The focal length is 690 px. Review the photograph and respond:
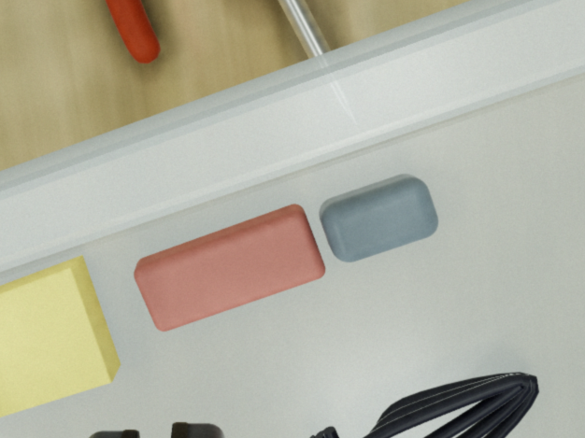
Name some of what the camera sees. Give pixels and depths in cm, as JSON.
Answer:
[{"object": "red rectangular block", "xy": [248, 262], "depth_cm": 20.0}, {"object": "blue-grey block", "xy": [348, 225], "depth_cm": 19.5}]

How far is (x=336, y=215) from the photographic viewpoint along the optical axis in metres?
0.20

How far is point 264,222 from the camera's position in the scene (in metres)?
0.20

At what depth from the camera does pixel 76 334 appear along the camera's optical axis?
201mm

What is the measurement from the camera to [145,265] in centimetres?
20.0

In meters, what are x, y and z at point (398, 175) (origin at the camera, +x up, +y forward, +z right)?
(0.013, 0.205, 0.030)

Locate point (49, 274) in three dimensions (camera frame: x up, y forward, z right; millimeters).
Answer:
(-16, 198, -72)

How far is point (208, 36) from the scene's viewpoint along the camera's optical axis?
202 millimetres

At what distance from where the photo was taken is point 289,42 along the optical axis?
0.667 ft

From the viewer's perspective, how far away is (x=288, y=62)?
8.05 inches

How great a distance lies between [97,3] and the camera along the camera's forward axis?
0.650 ft
